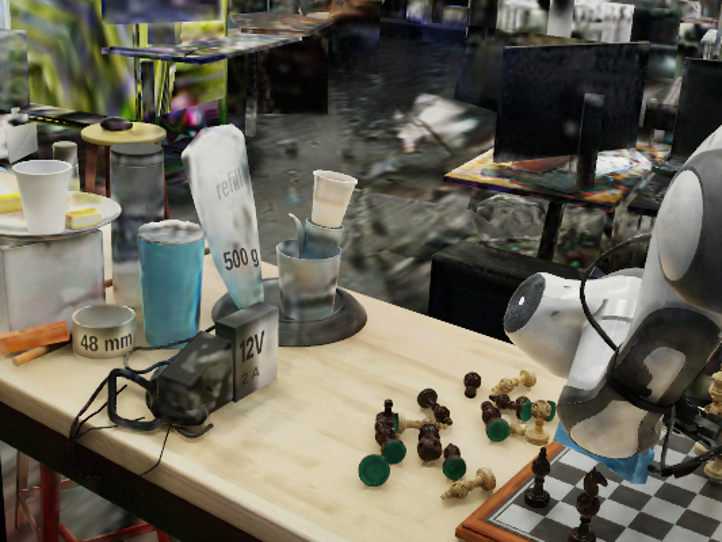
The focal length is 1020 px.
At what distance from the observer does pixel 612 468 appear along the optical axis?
1062mm

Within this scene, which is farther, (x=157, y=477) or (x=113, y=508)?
(x=113, y=508)

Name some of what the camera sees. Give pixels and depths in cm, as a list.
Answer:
- orange block (16,340): 146.6 cm
- grey mug (316,281): 154.8 cm
- blue cylinder (160,268): 146.6 cm

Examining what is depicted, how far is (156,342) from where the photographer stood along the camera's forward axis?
1515mm

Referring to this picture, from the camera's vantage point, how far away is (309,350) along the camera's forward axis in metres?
1.54

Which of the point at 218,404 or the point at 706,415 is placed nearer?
the point at 706,415

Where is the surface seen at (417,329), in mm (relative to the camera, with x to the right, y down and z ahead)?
(91, 95, 1632)

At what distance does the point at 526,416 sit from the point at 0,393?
72.1cm

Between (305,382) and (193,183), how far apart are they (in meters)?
0.34

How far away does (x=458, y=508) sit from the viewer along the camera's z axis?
116.2 cm

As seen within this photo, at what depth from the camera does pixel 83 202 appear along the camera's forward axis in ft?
5.35

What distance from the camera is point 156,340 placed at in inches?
59.63

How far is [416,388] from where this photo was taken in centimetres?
144.0

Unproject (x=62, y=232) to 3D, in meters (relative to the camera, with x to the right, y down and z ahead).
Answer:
(-0.437, -0.057, 1.506)

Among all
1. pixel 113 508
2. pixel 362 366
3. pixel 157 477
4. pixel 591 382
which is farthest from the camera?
pixel 113 508

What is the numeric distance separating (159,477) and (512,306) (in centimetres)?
49.1

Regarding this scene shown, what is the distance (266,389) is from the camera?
4.644 ft

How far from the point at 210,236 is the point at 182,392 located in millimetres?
312
